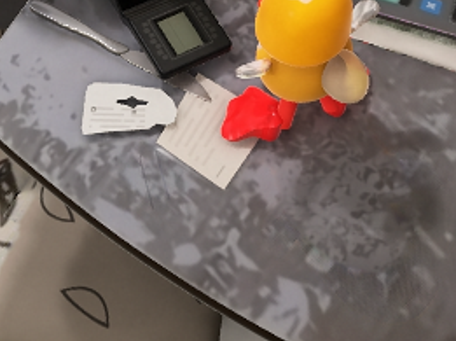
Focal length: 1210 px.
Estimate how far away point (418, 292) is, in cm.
101.2
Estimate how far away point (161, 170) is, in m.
1.067
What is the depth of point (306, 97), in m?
1.026
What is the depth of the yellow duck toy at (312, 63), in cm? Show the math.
Physical size ≈ 9.8 cm
Opposite edges: (256, 48), (368, 78)
Apparent size = √((368 - 256)² + (78 - 48)²) = 116 px
Depth = focal length × physical size / apparent size = 1210 × 9.8 / 116 = 102.2 cm
